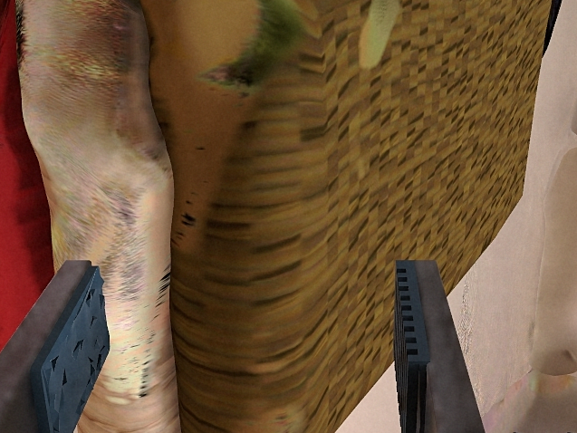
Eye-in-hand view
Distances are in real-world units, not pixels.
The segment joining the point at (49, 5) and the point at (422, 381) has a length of 20.7 cm.
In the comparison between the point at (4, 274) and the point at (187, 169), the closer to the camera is the point at (187, 169).
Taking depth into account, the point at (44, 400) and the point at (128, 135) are 15.8 cm apart.
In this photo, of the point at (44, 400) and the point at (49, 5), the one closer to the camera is the point at (44, 400).
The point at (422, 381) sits 15.3 cm from the camera.
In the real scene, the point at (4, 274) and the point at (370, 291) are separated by 14.6 cm, point to point.
